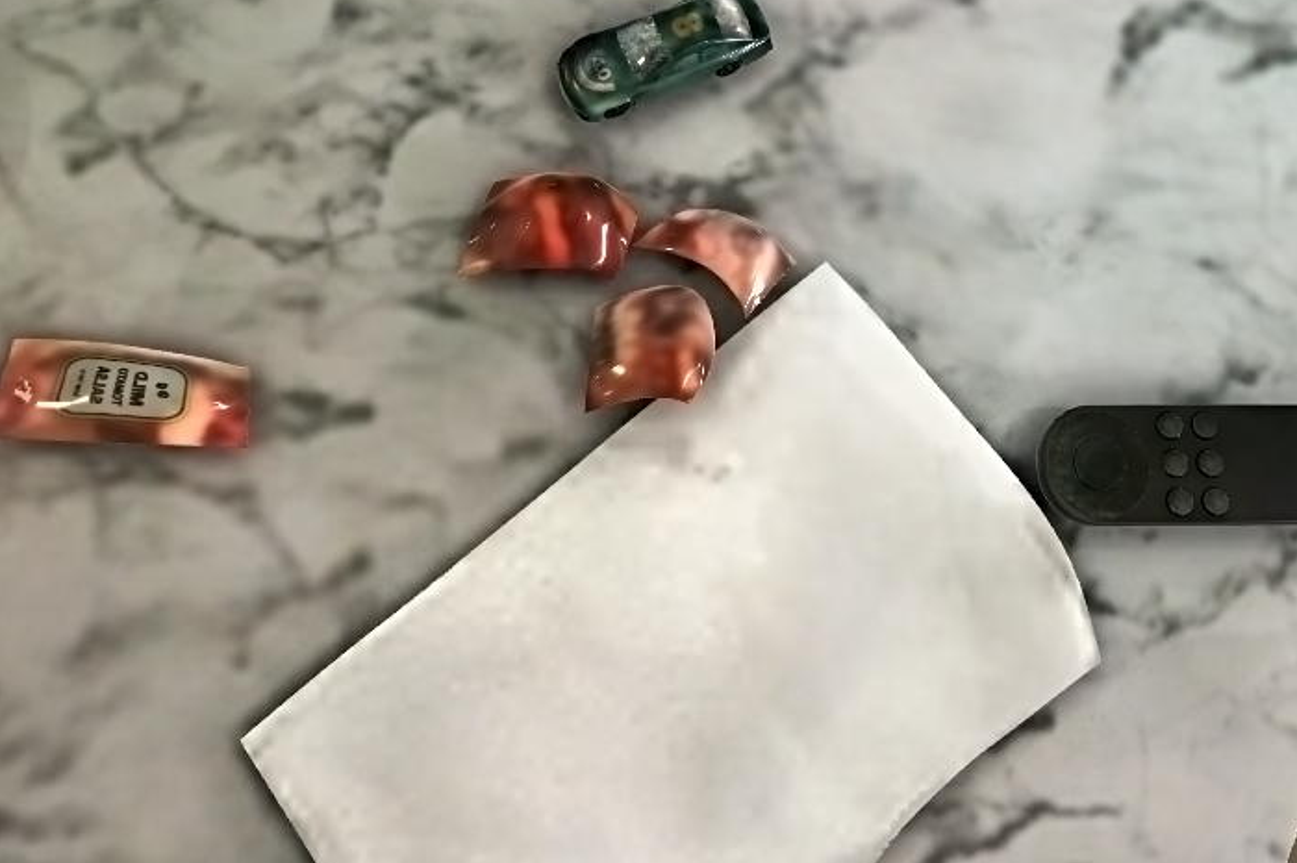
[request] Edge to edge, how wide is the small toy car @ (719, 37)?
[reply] 25 mm
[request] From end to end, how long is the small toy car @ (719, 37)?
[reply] 72 mm
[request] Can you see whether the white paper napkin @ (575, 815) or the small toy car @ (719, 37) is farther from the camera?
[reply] the small toy car
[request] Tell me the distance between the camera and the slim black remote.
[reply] 350 mm
